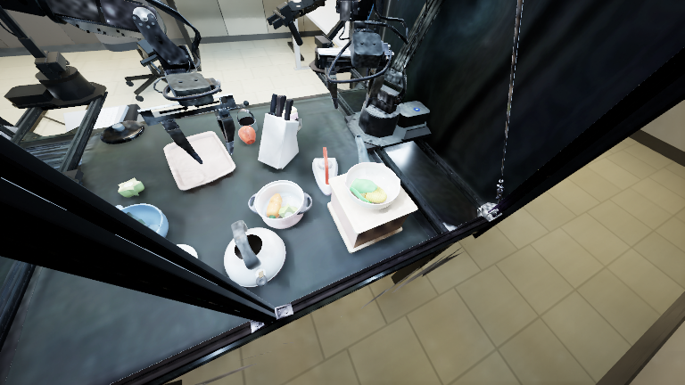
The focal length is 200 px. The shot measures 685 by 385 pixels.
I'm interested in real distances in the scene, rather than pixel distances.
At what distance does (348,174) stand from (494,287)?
131.2 cm

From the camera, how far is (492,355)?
993 millimetres

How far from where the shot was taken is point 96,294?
38.8 cm

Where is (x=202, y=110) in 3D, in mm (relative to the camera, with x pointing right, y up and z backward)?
(-264, 154, -377)

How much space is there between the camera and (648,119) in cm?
30.0

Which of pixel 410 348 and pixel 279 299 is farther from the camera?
pixel 410 348

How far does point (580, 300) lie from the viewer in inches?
46.27

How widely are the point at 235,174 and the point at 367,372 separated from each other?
1.04 m

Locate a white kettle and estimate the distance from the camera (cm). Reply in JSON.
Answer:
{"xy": [243, 256], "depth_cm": 34.2}

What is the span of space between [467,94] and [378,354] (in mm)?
1140

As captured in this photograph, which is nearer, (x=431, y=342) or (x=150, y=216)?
(x=150, y=216)

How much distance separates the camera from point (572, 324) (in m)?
1.10

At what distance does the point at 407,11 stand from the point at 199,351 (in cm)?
99.8

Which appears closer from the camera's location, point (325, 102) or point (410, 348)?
point (325, 102)

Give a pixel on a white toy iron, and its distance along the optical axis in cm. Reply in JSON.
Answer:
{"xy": [322, 167], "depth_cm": 58.0}

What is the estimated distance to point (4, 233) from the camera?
62 millimetres

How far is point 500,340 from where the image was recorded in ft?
3.38

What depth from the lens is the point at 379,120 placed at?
0.63 m

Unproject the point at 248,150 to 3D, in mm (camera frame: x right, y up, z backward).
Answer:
(-305, 137, -648)

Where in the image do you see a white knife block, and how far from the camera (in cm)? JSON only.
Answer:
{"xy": [275, 148], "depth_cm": 56.5}

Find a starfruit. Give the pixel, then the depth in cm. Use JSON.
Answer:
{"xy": [135, 187], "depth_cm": 50.6}
